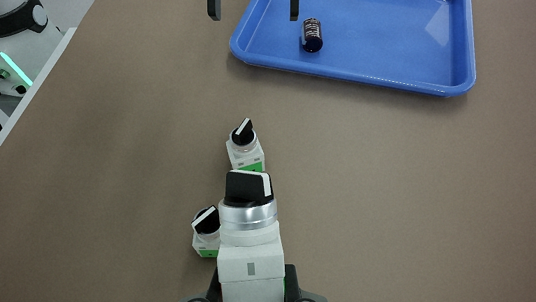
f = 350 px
Sideways distance, fingertips to the small component @ (308,33)?
=> right 0.065m
How far does the hand have to reach forward to get level with the small component @ (308,33)?
=> 0.332m
